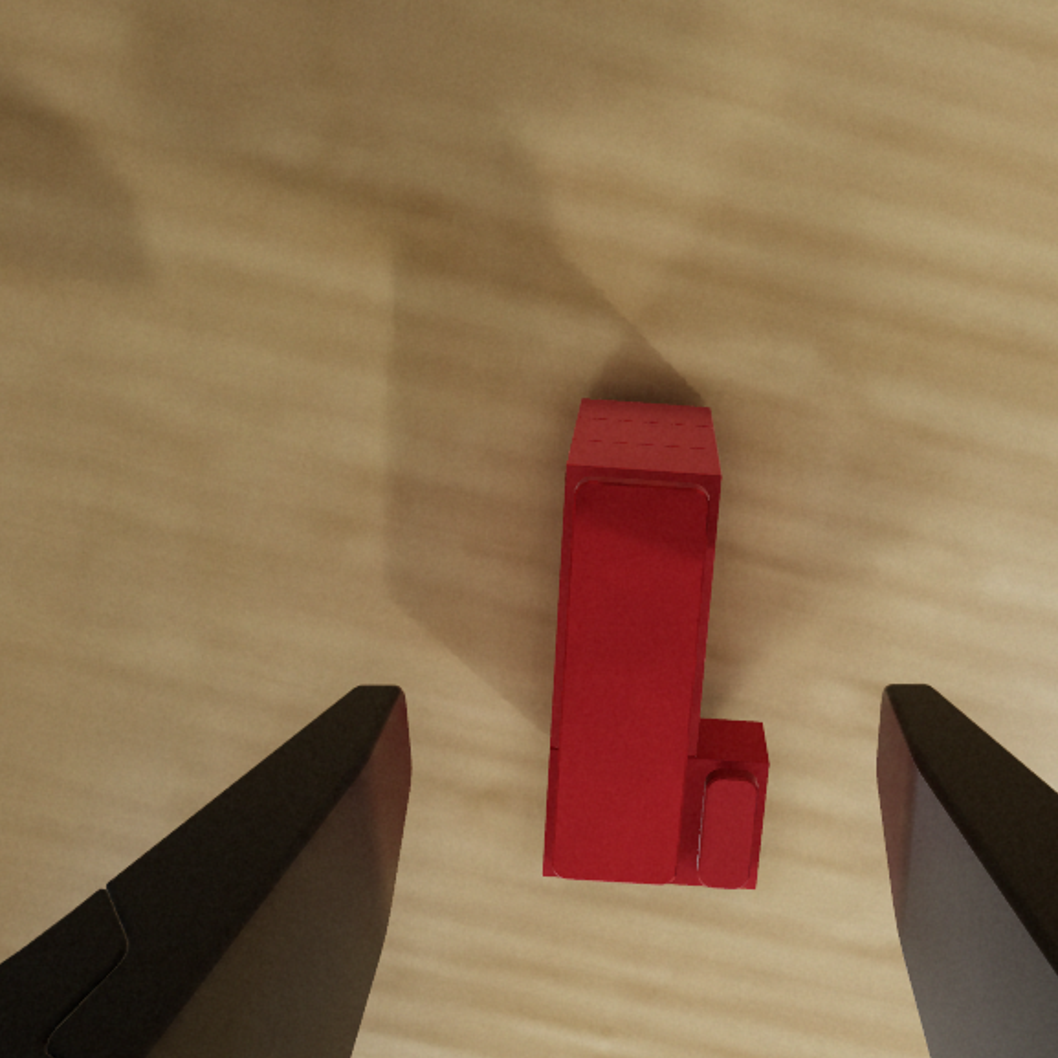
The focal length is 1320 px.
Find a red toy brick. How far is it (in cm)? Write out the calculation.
Location: (661, 760)
Edges: (651, 885), (679, 405)
Apparent size = √((679 - 651)² + (885 - 405)²) = 481 px
Real size ≈ 5.4 cm
Depth = focal length × real size / apparent size = 1320 × 5.4 / 481 = 14.8 cm
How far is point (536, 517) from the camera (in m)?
0.17
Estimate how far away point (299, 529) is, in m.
0.17
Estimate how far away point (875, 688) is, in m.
0.17
